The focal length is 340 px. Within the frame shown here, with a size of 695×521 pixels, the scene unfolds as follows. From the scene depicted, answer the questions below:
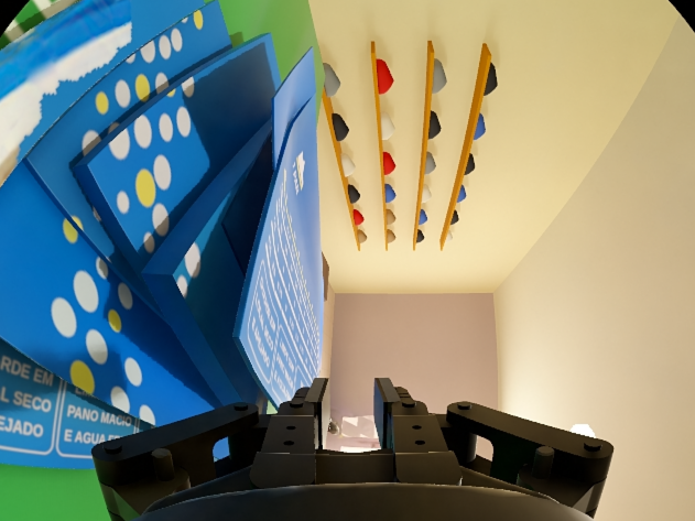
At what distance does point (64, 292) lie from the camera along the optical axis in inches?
4.62

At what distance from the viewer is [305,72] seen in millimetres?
286

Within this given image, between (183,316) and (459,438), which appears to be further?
(183,316)

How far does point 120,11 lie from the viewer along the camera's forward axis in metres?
0.117

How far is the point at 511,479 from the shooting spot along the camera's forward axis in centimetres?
7.3

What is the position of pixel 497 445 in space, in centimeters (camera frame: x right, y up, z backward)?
(4.3, -5.3, -8.0)

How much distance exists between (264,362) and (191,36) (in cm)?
25.3

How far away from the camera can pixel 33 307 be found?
9.6 centimetres

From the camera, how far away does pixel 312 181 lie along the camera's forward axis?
39.8cm

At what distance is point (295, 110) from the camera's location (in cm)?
29.4

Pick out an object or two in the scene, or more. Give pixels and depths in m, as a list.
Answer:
- flat blue box (284, 285): 0.265 m

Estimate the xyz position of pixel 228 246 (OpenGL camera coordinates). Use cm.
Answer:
(-7.7, 0.9, -21.0)

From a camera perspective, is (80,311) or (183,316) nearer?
(80,311)

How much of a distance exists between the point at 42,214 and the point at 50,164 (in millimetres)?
23

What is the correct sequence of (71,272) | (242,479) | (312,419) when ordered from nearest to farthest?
(242,479) < (312,419) < (71,272)

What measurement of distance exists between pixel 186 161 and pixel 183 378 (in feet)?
0.492

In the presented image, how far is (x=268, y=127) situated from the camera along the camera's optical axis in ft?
1.037
